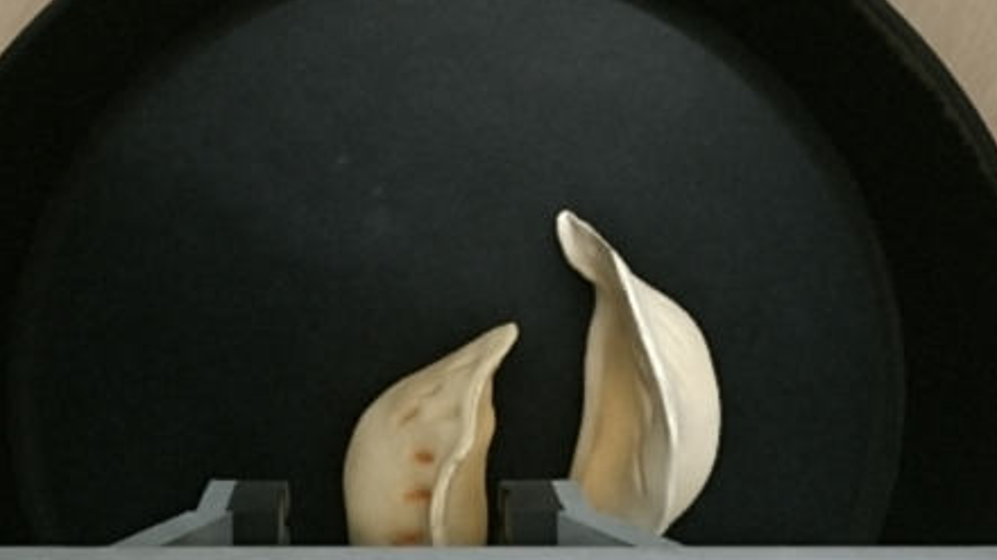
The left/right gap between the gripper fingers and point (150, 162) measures 5.1 cm left.
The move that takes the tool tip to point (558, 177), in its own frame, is 3.5 cm right, 6.4 cm up and 1.7 cm forward.
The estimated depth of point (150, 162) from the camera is 19.7 cm.
